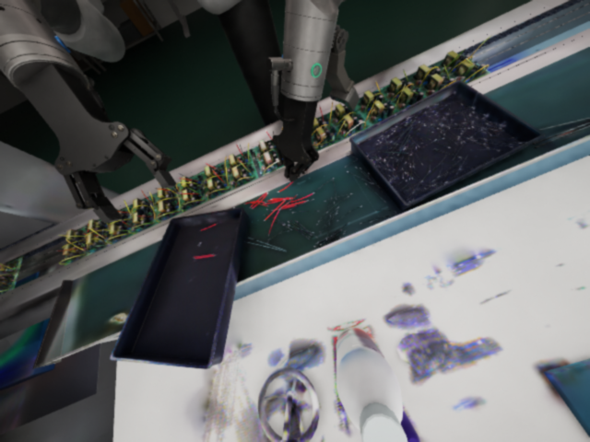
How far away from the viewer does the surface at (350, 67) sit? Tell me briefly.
Approximately 163.0 centimetres.
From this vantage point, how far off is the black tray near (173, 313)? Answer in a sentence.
The black tray near (173, 313) sits about 29.3 centimetres away.
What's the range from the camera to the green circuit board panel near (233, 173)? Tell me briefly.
Estimated at 41.3 centimetres.
